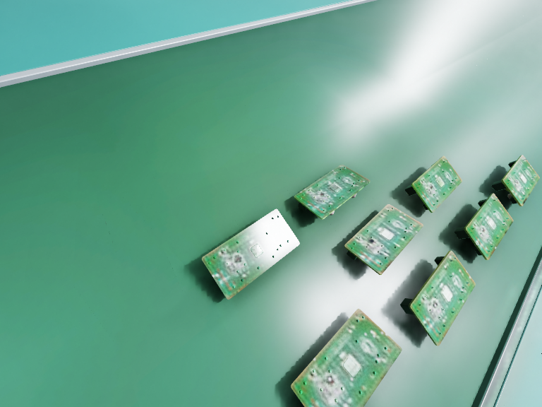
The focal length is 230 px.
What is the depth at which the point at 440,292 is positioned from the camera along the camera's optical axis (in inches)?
5.73

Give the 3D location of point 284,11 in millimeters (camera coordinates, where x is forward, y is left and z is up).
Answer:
(334, -20, 280)

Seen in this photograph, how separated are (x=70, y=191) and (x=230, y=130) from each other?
12.7cm

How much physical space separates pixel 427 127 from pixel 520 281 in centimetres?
16.7

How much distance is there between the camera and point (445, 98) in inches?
11.52

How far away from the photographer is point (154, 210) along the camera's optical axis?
0.523 ft

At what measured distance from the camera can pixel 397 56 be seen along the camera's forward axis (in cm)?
33.0

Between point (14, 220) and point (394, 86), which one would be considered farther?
point (394, 86)

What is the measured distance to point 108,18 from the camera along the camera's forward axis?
25.6cm

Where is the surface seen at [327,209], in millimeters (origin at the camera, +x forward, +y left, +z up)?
(161, -40, -4)

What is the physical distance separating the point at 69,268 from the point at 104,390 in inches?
2.68

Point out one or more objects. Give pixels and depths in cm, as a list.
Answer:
- green circuit board [447,278]: 15.1 cm

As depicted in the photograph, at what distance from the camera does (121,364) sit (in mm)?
116

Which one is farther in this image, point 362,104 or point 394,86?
point 394,86

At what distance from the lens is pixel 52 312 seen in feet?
0.402

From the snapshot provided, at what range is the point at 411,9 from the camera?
43.3 cm

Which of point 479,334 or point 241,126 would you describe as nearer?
point 479,334

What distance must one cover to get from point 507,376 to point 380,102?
0.839 ft
